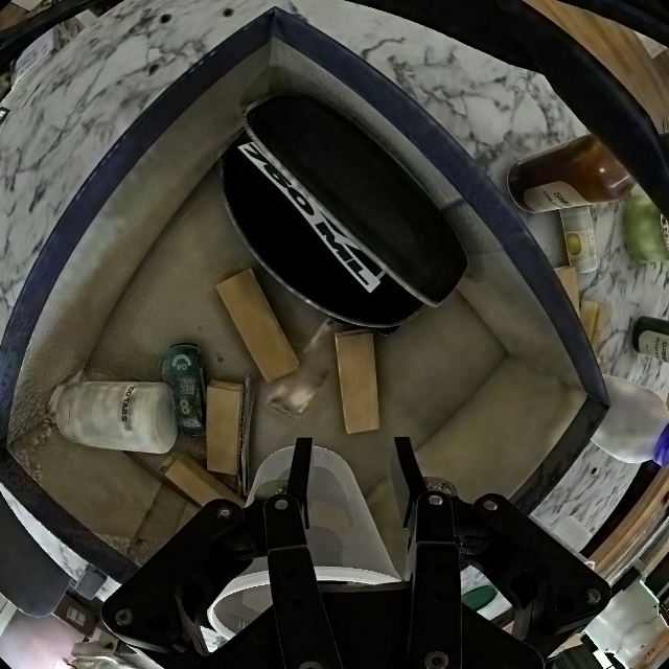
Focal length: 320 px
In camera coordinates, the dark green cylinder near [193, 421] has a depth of 21.8 cm.
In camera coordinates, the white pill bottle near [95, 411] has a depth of 17.7 cm.
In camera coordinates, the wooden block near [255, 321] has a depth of 20.9 cm.
